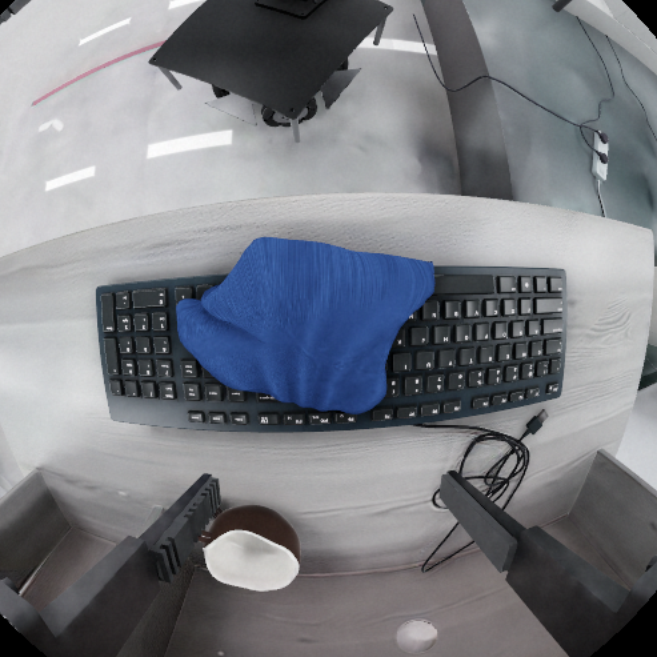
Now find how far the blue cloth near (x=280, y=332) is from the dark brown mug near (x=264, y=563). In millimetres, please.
roughly 291 millimetres
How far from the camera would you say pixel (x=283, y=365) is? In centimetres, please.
roughly 21 centimetres
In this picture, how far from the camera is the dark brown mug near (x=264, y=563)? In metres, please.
roughly 0.28 metres
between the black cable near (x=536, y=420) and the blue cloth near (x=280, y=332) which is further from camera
the black cable
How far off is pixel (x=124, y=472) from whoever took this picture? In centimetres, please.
roughly 28 centimetres
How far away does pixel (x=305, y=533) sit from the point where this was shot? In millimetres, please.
roughly 298 millimetres
